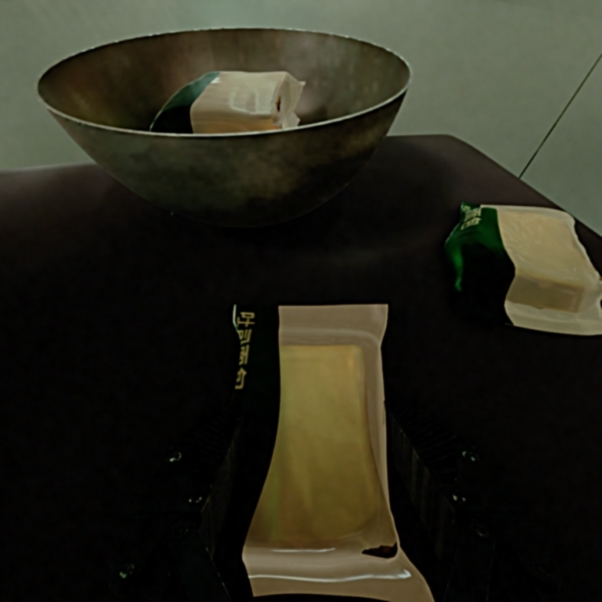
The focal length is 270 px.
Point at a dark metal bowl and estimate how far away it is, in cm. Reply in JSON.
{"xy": [363, 83], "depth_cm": 28.3}
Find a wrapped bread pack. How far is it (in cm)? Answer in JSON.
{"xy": [312, 412], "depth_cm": 14.9}
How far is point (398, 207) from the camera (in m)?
0.33
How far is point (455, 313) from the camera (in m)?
0.24
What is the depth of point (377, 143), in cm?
19.8
